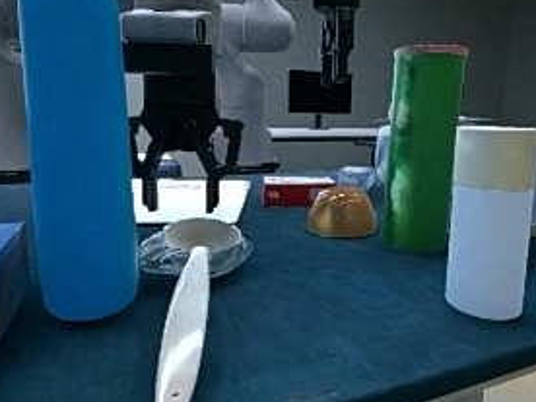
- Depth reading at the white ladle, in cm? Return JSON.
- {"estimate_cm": 38.7}
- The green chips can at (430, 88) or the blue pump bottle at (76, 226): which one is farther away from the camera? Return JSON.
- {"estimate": "green chips can"}
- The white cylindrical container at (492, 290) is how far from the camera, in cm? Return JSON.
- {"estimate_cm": 28.3}
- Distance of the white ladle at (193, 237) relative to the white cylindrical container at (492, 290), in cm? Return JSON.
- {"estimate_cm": 25.3}
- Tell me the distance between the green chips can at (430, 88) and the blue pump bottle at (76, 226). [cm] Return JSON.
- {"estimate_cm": 32.2}
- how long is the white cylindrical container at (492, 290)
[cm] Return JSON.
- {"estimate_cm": 9.0}
